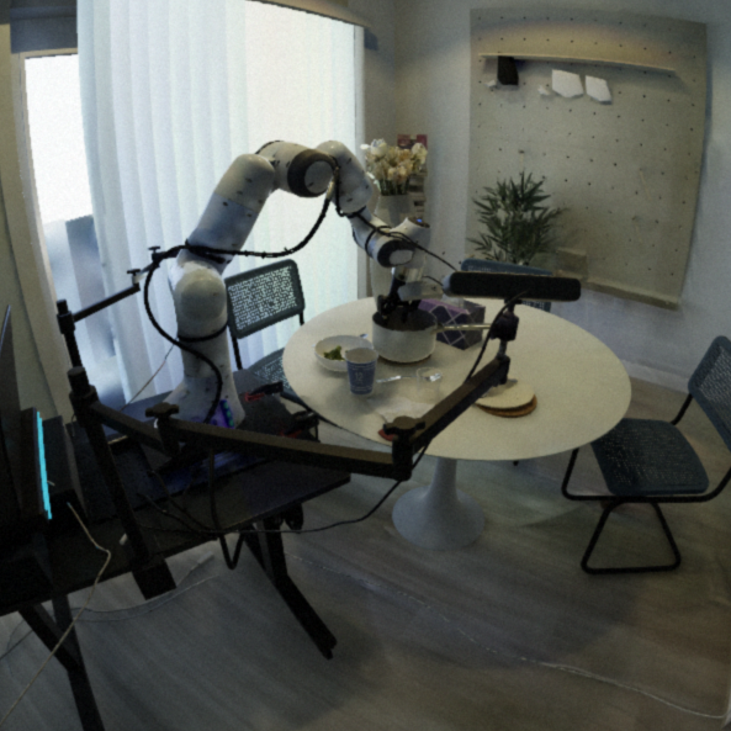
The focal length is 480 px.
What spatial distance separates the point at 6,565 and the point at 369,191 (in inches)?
42.36

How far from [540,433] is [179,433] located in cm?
89.8

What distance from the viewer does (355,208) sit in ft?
3.601

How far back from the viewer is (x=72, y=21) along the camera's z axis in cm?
135.8

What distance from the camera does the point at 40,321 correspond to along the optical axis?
5.153 ft

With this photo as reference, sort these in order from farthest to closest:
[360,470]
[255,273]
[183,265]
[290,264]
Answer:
1. [290,264]
2. [255,273]
3. [183,265]
4. [360,470]

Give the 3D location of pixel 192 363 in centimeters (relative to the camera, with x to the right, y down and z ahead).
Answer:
(-37.1, -0.7, 99.7)

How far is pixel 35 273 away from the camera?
150.5 centimetres

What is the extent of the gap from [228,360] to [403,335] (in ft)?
1.763

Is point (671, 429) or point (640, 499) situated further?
point (671, 429)

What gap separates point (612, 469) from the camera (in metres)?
1.467

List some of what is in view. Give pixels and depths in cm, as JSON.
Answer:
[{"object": "dried flowers", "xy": [386, 173], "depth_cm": 152.2}, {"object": "chair", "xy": [644, 486], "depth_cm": 138.3}]

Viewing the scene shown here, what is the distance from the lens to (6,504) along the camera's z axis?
69.2cm

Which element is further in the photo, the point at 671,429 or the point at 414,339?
the point at 671,429

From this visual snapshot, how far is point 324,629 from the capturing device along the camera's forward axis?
132.7 cm

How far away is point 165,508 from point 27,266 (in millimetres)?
1211

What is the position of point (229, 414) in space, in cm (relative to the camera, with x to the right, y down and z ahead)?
(-30.5, 11.0, 105.7)

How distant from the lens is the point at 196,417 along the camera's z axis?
40.26 inches
